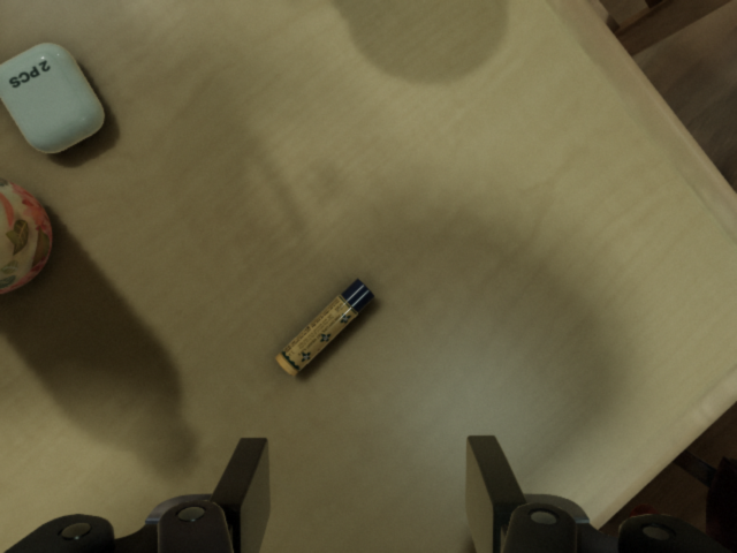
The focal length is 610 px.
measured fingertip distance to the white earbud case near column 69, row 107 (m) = 0.270
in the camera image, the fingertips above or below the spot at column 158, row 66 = below
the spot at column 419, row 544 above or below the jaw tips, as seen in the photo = below
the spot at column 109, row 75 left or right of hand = left
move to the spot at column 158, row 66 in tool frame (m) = 0.121 left, then 0.145 up, then 0.209 forward
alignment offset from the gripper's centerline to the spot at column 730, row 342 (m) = 0.238 right, then 0.025 down
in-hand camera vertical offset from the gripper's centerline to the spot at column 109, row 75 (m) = 0.139 up
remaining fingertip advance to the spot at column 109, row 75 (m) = 0.206
